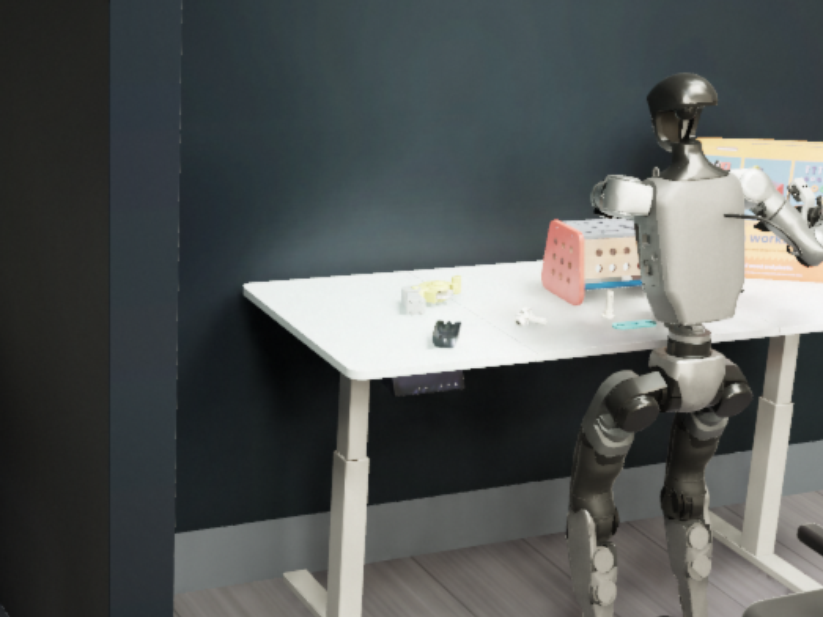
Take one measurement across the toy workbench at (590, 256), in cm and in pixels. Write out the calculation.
Real size ≈ 15.2 cm
Opposite edges: (589, 220), (591, 289)
Apparent size = √((591 − 589)² + (289 − 220)²) = 69 px
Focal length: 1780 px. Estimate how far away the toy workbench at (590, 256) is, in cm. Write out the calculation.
Depth = focal length × real size ÷ apparent size = 1780 × 15.2 ÷ 69 = 392.1 cm
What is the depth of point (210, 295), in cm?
382.7
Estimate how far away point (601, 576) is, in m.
3.683
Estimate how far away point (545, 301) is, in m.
3.870
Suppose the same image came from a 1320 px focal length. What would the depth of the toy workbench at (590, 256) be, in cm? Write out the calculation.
Depth = focal length × real size ÷ apparent size = 1320 × 15.2 ÷ 69 = 290.8 cm
